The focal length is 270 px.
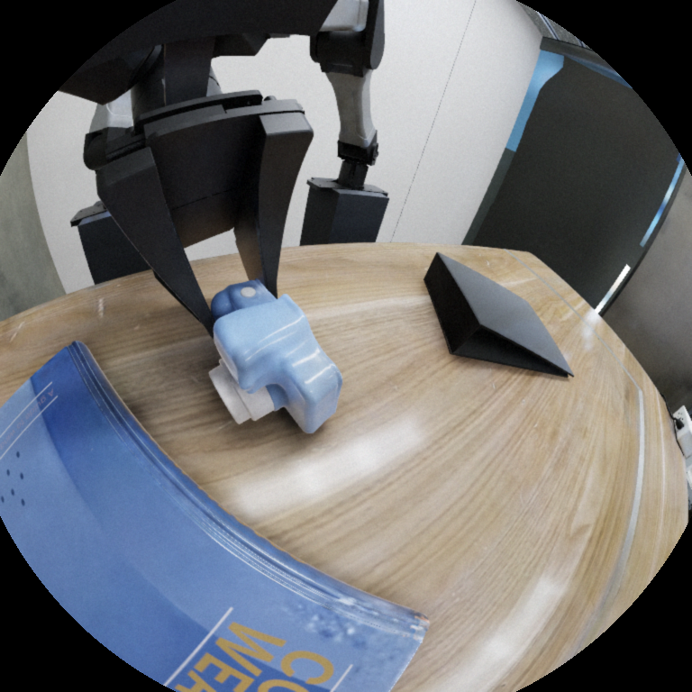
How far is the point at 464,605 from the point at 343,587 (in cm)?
7.5

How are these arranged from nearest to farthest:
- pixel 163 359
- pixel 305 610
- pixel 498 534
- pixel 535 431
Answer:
pixel 305 610 < pixel 498 534 < pixel 163 359 < pixel 535 431

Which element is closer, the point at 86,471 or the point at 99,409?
the point at 86,471

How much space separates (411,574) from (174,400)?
0.515 ft

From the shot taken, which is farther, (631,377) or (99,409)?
(631,377)

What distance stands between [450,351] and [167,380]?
0.686 ft

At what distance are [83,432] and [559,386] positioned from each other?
386 millimetres

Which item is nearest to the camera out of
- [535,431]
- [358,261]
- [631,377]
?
[535,431]

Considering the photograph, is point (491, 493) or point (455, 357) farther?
point (455, 357)

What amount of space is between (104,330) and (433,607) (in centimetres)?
27.4

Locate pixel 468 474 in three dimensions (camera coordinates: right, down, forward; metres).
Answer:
(0.075, 0.079, 0.139)

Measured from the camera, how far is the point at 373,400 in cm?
16.2

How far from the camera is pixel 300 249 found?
273mm

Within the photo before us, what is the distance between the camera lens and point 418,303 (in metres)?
0.252

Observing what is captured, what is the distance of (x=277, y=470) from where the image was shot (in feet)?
0.391

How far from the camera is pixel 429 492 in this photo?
0.417ft

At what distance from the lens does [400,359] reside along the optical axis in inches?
7.57

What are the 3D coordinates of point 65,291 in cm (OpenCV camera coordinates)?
(-119.4, -23.2, 65.6)

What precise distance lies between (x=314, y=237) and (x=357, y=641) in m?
0.683

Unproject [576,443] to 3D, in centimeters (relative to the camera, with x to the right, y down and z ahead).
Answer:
(21.7, 9.2, 17.2)

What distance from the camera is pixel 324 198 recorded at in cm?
53.4

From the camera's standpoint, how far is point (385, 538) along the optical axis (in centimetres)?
10.6

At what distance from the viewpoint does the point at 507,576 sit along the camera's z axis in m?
0.092
